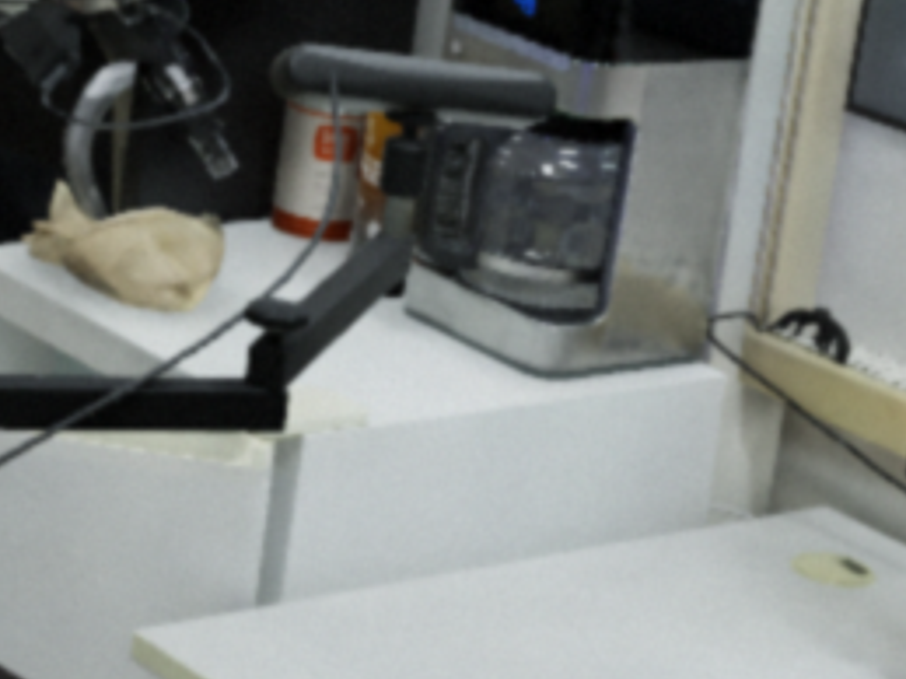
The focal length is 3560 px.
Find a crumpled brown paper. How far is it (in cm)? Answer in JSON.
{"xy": [131, 264], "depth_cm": 298.8}
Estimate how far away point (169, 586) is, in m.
2.755
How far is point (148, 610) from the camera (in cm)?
276.2
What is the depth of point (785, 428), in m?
3.219
